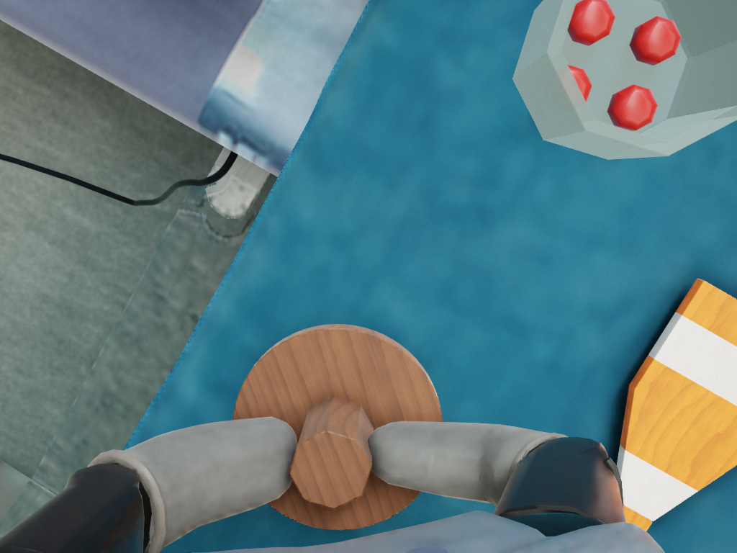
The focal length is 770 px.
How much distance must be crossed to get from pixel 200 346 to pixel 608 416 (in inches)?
4.79

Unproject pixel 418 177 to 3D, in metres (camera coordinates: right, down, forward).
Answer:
(0.014, -0.028, 0.219)

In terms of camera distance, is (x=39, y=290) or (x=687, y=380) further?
(x=39, y=290)

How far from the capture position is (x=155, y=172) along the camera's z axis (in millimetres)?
963

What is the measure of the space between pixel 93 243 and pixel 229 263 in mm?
174

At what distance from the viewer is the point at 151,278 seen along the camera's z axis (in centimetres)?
98.1

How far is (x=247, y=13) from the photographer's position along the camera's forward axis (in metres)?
0.61

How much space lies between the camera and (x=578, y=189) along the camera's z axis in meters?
0.22

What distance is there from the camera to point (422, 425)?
0.16 m

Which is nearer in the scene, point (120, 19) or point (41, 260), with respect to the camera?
point (120, 19)

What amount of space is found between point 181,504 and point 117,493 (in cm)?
2.0

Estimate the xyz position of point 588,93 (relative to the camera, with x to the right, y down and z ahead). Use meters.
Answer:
(0.058, -0.048, 0.203)

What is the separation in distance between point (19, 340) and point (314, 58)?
618 millimetres

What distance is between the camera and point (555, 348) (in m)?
0.22

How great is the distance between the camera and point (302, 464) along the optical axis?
0.16m

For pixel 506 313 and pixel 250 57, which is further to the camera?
pixel 250 57

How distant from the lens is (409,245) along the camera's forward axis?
221mm
